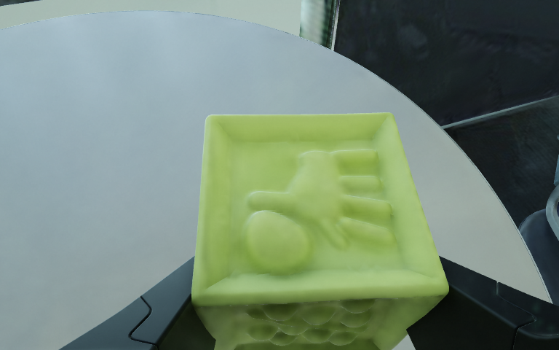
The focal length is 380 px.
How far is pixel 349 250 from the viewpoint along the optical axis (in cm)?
8.8

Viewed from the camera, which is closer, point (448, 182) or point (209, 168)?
point (209, 168)

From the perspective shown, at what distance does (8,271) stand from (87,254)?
2.83 inches

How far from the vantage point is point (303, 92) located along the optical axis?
516mm

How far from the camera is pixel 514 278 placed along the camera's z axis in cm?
37.0

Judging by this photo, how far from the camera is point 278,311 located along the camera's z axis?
0.088 metres

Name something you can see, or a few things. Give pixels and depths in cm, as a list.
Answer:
- yellow green block [357,234]: 8.9 cm

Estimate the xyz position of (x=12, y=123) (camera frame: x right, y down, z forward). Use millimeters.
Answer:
(-331, -63, 474)

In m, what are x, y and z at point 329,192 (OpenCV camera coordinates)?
(0.012, 0.004, 0.094)

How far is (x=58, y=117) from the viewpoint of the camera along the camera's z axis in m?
0.482

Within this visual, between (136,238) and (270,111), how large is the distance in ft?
0.737

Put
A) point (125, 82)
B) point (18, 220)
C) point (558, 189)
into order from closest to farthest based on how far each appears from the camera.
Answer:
1. point (18, 220)
2. point (125, 82)
3. point (558, 189)

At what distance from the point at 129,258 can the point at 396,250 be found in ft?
1.118

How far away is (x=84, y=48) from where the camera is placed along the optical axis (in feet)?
1.848

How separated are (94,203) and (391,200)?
0.387 meters

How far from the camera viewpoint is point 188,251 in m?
0.380

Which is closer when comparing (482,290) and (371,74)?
(482,290)

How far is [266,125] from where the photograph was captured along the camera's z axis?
0.106m
